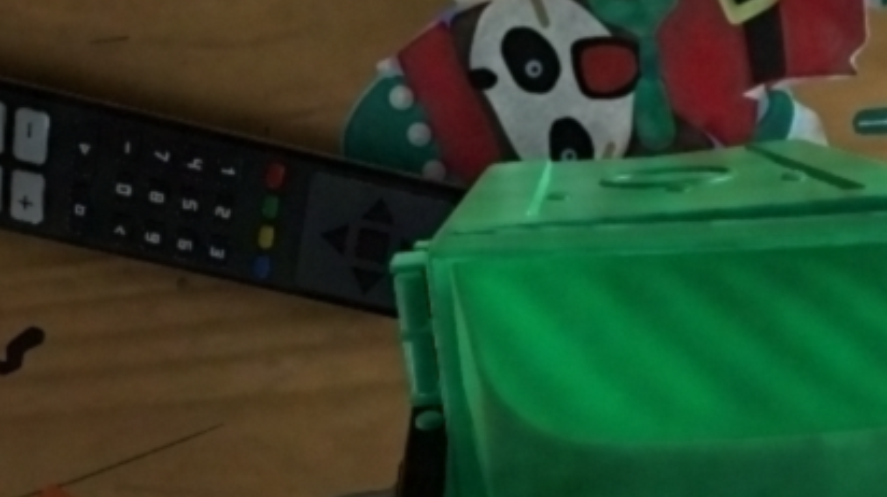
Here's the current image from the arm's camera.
Give the lateral move that would center the gripper on the black remote control near [95, 162]. -> 0.128 m left
Along the approach vector, what's the offset from the TCP to the black remote control near [95, 162]? -> 0.076 m
Measure how far the black remote control near [95, 162] sits above or below the gripper's centerline in the wrist view. -> 0.024 m up
